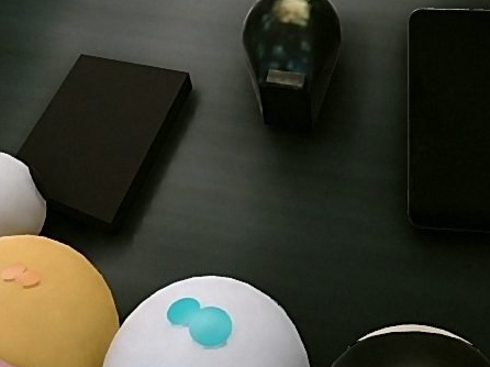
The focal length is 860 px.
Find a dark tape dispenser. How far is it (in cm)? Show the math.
Location: (274, 26)
Opposite edges: (242, 35), (339, 49)
Size in pixels = sqrt((339 - 242)**2 + (49 - 35)**2) = 98 px
Physical size ~ 6.8 cm
Depth = focal length * physical size / size in pixels = 860 * 6.8 / 98 = 59.7 cm
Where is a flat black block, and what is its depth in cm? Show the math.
Location: (107, 102)
Opposite edges: (58, 211), (134, 62)
Size in pixels = sqrt((134 - 58)**2 + (211 - 62)**2) = 167 px
Physical size ~ 12.2 cm
Depth = focal length * physical size / size in pixels = 860 * 12.2 / 167 = 62.8 cm
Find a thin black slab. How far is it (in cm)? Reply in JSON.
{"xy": [478, 108], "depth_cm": 56.2}
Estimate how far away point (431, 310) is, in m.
0.511
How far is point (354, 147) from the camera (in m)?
0.583
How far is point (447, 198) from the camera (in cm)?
52.6
